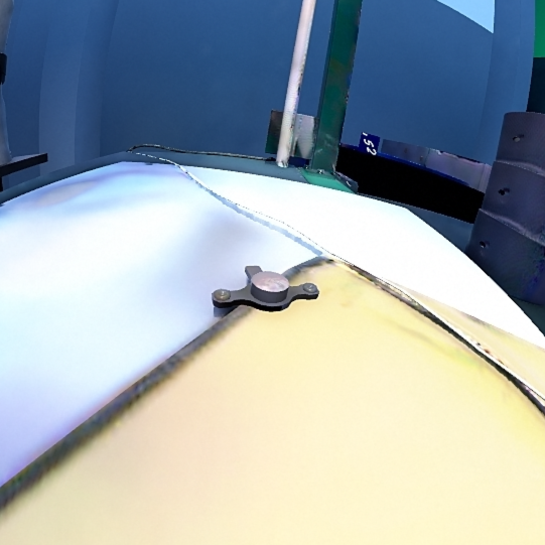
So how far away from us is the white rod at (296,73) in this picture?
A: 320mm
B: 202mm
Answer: A: 320mm
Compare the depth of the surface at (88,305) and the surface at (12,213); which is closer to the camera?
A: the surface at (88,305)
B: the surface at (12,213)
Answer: A: the surface at (88,305)
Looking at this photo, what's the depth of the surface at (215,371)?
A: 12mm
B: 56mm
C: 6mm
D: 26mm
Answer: B: 56mm
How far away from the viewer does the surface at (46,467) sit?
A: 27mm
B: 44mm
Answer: A: 27mm
